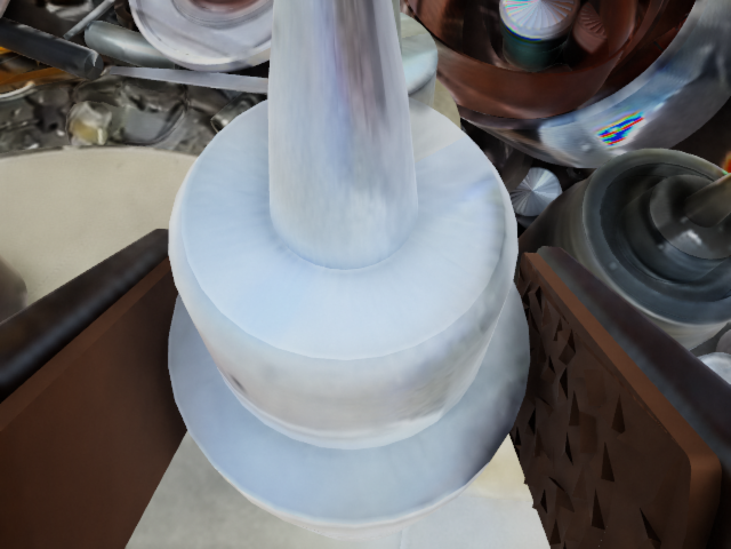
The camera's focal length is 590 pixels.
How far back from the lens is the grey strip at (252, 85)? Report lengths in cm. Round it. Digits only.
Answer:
25
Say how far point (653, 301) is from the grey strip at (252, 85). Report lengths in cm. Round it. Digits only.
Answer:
18
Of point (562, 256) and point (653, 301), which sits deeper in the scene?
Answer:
point (653, 301)
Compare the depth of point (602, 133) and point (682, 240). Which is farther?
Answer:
point (602, 133)
